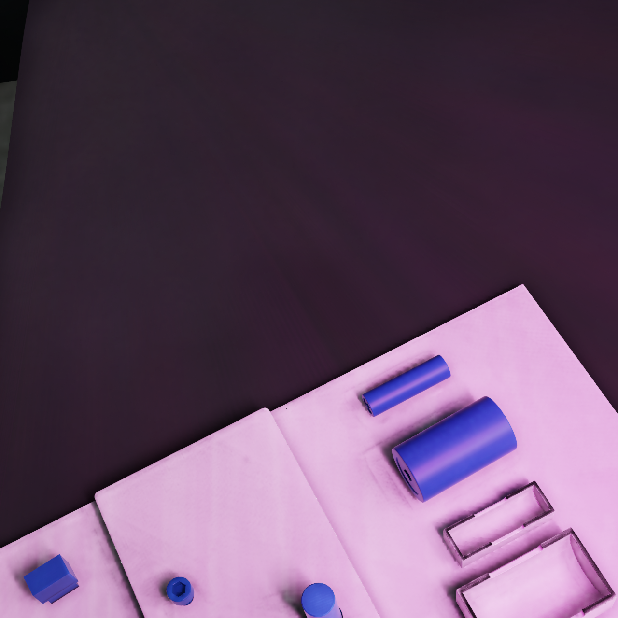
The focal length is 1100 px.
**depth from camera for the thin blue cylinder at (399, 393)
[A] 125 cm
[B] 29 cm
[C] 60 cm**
[C]

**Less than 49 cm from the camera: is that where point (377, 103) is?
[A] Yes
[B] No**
[B]

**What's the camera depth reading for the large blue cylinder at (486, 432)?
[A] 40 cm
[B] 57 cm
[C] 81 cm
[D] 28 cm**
[B]

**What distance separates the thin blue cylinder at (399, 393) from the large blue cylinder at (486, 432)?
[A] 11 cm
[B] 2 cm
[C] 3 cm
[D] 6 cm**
[D]

